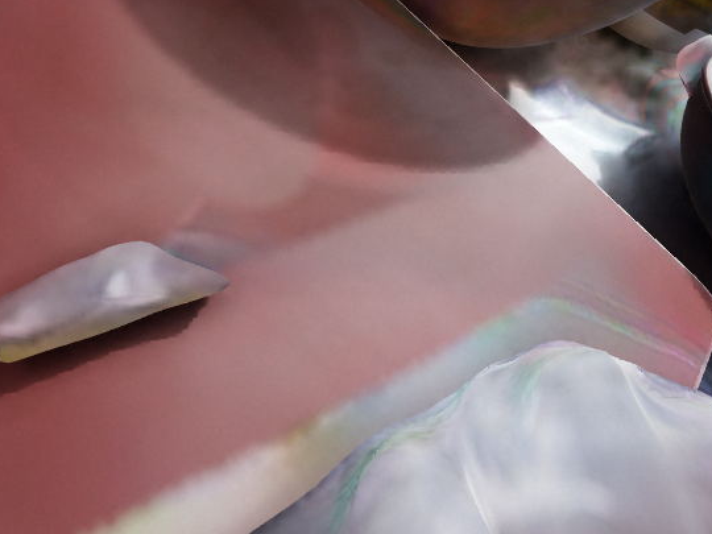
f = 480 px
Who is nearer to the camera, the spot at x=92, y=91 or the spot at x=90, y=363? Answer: the spot at x=90, y=363
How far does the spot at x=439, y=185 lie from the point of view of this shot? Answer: 14.5 cm
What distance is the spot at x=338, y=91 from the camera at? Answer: 15.1 cm
